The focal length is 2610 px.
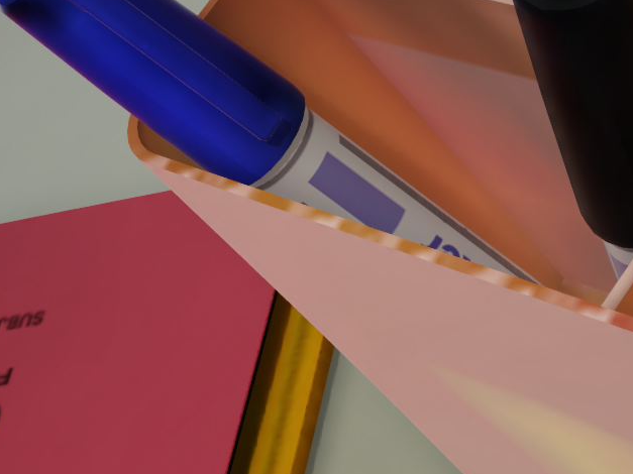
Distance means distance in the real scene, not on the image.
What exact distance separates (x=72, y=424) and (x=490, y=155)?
0.346 ft

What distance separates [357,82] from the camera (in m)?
0.405

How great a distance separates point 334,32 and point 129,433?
3.92 inches

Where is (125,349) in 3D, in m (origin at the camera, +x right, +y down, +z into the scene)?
(-0.035, 0.021, 0.479)

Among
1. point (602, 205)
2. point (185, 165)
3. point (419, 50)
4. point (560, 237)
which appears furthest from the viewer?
point (560, 237)

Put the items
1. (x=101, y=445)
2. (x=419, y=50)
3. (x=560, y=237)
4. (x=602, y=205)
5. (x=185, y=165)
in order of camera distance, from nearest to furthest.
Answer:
(x=602, y=205) → (x=185, y=165) → (x=419, y=50) → (x=560, y=237) → (x=101, y=445)

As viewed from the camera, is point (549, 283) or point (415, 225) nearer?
point (415, 225)

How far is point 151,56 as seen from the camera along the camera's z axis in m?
0.357

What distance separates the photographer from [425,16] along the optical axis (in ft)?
1.228

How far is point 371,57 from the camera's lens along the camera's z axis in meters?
0.405

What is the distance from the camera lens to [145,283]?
19.19 inches

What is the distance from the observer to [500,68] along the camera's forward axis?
375 millimetres

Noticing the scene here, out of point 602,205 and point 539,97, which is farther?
point 539,97

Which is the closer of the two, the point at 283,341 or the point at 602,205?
the point at 602,205

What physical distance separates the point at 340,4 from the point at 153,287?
0.110m

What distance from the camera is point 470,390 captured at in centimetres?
37.4

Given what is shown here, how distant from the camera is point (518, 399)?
0.362m

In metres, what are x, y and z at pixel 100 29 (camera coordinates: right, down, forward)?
(-0.029, -0.028, 0.356)

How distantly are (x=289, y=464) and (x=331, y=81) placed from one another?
0.260ft

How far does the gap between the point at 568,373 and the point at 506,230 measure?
102 millimetres

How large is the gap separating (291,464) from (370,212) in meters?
0.082

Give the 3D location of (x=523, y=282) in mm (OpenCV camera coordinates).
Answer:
(25, 6, 314)

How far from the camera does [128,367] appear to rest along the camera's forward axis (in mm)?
476
